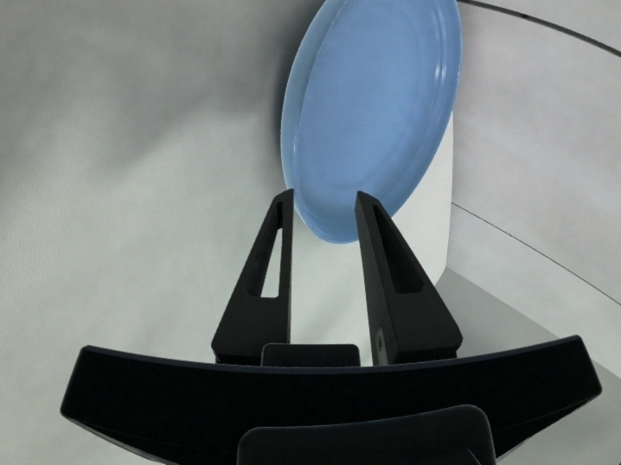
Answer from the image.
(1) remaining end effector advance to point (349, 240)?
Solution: 63 millimetres or so.
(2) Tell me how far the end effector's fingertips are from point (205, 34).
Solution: I estimate 83 millimetres.
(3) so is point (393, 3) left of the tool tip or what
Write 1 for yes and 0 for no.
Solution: 0
